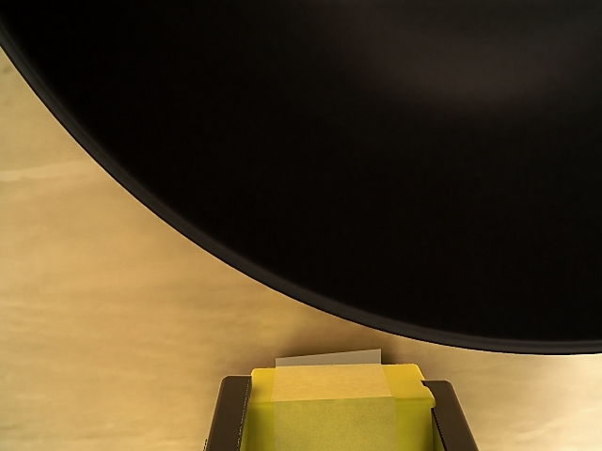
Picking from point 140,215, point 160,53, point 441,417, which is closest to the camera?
point 160,53

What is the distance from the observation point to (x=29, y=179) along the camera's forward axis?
16.2cm

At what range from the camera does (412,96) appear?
0.476 ft

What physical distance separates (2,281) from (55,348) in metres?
0.021

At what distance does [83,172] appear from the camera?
16.2 cm

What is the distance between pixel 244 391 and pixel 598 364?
92 mm

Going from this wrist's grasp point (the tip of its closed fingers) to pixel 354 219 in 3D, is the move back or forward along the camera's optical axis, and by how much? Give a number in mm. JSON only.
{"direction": "back", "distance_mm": 40}

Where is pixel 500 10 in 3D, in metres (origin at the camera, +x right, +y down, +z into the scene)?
(0.041, -0.044, 0.146)

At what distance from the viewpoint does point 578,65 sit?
145 mm

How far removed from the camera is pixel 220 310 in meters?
0.173

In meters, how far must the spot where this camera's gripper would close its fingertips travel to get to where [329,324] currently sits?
0.022

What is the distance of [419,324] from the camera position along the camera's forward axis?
10.1 cm

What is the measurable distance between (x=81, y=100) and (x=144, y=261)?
0.080m

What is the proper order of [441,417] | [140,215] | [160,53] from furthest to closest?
[140,215]
[441,417]
[160,53]

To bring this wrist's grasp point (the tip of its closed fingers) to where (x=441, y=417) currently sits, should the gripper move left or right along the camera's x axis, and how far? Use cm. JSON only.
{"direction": "right", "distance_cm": 2.0}

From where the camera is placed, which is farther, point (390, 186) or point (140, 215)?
point (140, 215)

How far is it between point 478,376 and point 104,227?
99 millimetres

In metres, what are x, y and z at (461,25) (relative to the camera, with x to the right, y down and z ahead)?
(0.033, -0.041, 0.147)

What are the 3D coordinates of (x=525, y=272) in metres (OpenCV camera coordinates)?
(0.037, 0.008, 0.116)

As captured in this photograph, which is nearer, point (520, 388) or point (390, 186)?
point (390, 186)

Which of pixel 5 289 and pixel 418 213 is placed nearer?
pixel 418 213

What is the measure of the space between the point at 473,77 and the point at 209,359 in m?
0.092

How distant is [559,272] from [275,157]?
0.051 metres

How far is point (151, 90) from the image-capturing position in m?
0.110

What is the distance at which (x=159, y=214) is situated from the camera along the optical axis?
0.095m

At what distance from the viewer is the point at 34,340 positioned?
0.176 meters

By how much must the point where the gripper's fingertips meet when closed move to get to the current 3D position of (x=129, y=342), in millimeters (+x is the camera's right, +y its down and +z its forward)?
(-51, -13, 16)
